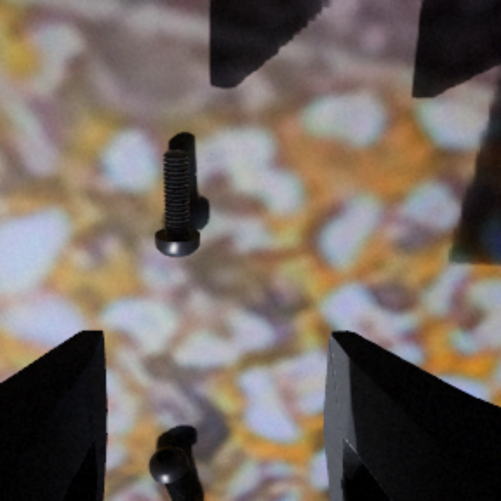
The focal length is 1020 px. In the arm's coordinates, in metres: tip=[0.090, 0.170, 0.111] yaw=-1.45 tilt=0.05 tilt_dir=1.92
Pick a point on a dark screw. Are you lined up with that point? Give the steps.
Dark screw: at (181, 232)
Spot straight below the gripper: (222, 228)
Offset right in the image ≈ -0.006 m
Offset up in the image ≈ 0.002 m
Image right, in the arm's axes = (cos(yaw), sin(yaw)) = (cos(-1.45), sin(-1.45)) = (0.121, -0.993)
Image up, in the arm's axes = (-sin(yaw), cos(yaw)) = (0.993, 0.121)
Move = offset right × image right + offset up × image up = -0.006 × (0.121, -0.993) + 0.002 × (0.993, 0.121) = (0.001, 0.006) m
Target = tip + move = (0.090, 0.170) + (0.001, 0.006) = (0.091, 0.176) m
Distance to move = √(0.001² + 0.006²) = 0.006 m
Lined up (within 0.02 m)? 0.006 < 0.02, so yes
